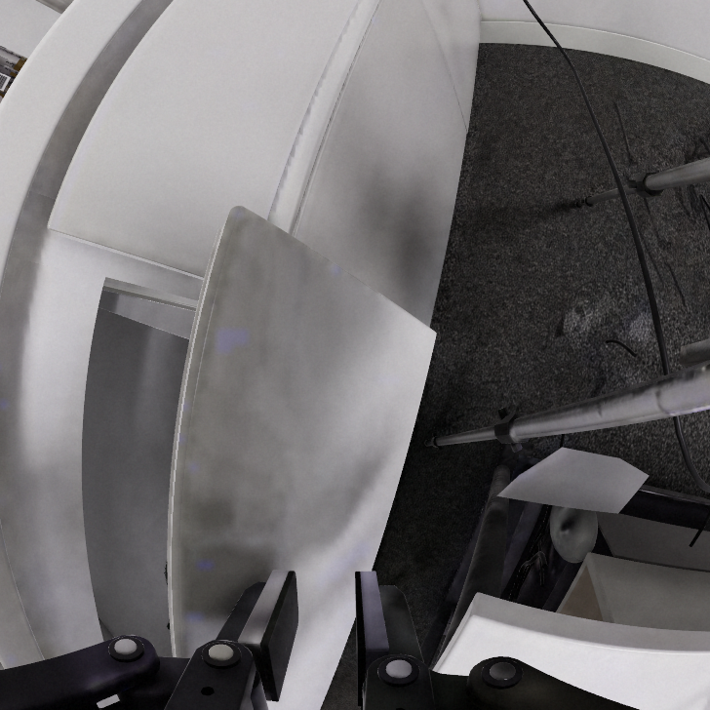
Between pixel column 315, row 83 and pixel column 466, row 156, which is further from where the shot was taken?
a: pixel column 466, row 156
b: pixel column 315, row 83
a: pixel column 466, row 156
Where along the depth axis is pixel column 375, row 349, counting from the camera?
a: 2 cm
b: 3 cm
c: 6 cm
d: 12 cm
d: 12 cm
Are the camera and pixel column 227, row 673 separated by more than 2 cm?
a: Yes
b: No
a: Yes
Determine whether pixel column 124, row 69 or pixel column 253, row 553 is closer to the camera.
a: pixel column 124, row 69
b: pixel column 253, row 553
b: pixel column 253, row 553
